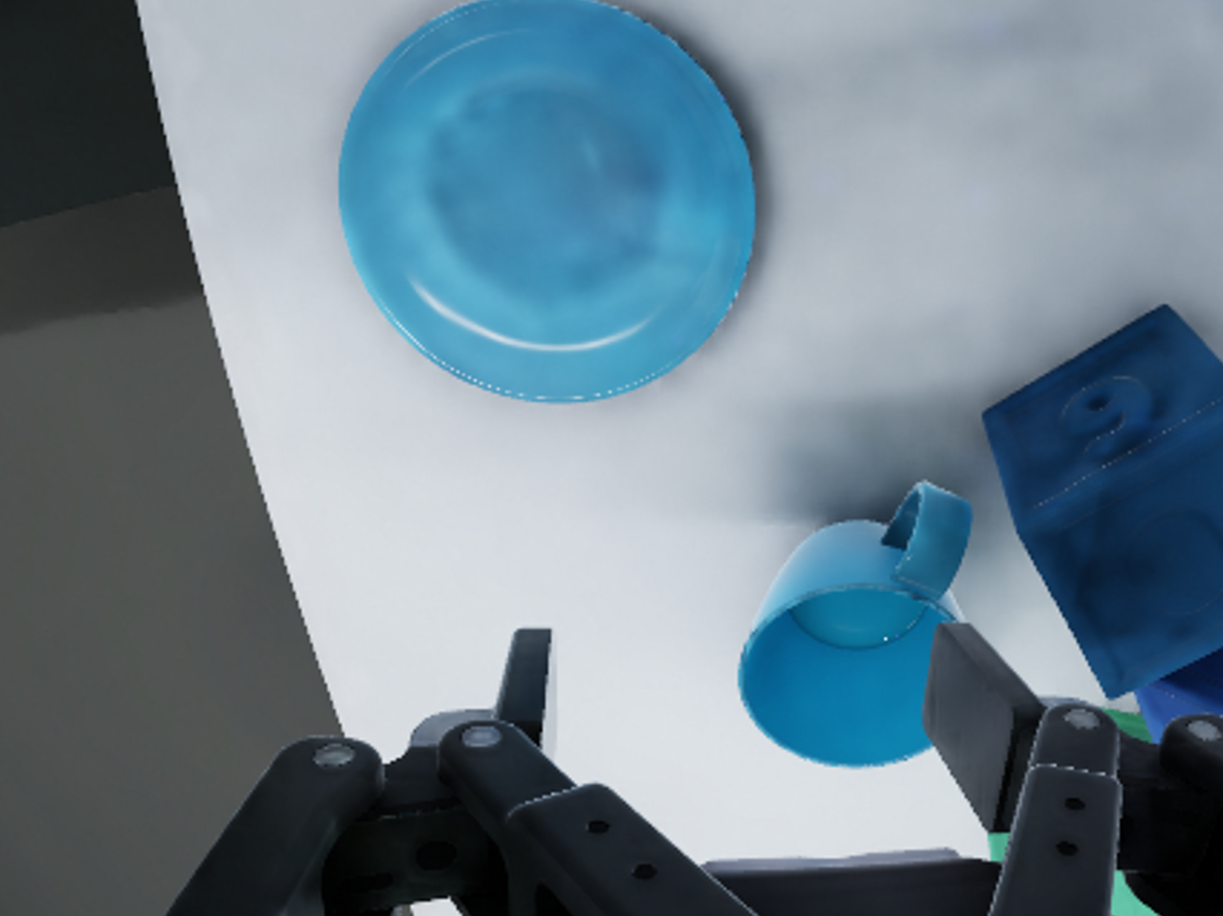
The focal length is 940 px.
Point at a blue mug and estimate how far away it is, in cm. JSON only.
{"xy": [808, 641], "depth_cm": 25.0}
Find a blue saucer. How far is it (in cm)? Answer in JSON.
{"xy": [509, 153], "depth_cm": 20.3}
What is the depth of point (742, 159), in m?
0.184
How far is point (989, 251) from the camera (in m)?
0.187
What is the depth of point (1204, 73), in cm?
14.9
